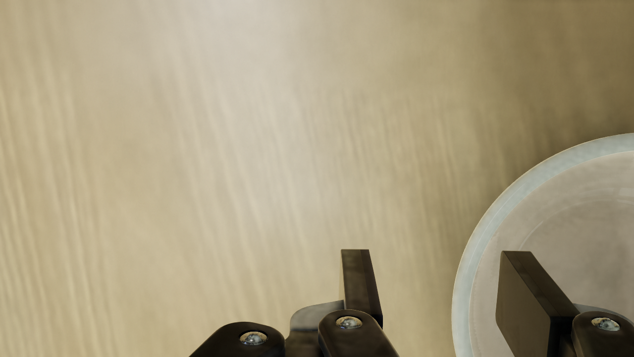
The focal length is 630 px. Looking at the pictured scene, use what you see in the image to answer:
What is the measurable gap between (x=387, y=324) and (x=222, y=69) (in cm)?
14.1

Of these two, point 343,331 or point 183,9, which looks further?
point 183,9

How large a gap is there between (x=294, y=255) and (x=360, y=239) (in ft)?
0.104

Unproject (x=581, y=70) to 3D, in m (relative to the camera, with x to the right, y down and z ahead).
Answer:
(0.114, -0.046, 0.271)

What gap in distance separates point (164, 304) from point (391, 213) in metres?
0.118

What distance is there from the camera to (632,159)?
24.0 cm

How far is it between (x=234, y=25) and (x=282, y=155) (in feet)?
0.207

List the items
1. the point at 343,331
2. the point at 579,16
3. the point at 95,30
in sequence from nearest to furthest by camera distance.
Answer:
1. the point at 343,331
2. the point at 579,16
3. the point at 95,30

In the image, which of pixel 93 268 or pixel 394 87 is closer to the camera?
pixel 394 87

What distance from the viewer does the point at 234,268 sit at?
30.0cm

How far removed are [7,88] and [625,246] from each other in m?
0.292

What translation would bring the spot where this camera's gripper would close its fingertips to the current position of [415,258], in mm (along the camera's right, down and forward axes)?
(14, 9, 119)

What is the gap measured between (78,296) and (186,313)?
0.182 feet

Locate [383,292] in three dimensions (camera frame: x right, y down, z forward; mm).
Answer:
(31, 53, 293)

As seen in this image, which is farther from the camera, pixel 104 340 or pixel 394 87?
pixel 104 340

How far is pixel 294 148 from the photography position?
11.41 inches

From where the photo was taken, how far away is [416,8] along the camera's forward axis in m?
0.276

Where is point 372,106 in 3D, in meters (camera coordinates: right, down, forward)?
(0.025, -0.032, 0.283)

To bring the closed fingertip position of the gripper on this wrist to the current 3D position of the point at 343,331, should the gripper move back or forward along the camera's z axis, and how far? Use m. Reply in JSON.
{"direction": "back", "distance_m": 0.051}

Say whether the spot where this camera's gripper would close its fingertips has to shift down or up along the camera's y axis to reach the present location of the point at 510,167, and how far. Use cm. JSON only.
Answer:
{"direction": "up", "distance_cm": 3.3}

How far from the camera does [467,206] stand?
0.284 m

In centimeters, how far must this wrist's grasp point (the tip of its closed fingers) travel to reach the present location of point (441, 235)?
11.9

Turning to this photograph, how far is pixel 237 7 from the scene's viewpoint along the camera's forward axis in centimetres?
28.5

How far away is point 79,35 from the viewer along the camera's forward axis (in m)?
0.296

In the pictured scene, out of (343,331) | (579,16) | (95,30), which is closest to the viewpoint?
(343,331)

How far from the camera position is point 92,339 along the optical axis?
0.313 m

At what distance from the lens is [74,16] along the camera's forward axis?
0.295 m
